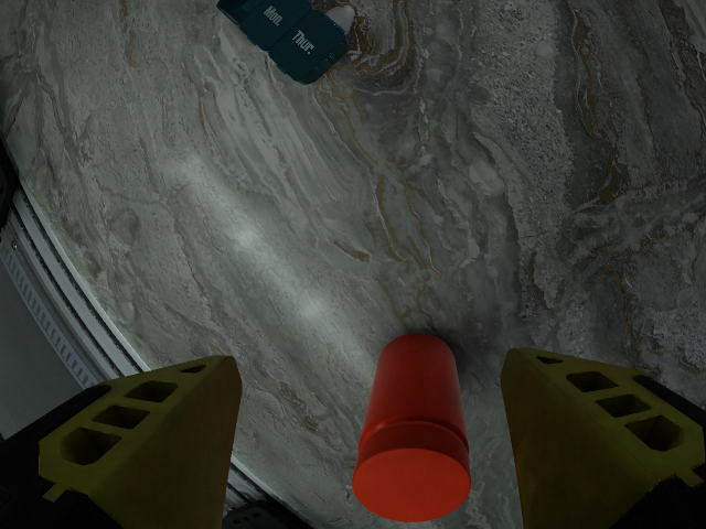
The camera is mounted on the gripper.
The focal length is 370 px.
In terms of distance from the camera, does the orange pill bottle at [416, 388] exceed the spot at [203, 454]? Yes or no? yes
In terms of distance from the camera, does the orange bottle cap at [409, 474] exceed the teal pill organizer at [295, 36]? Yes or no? no
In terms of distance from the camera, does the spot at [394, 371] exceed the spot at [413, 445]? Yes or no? yes
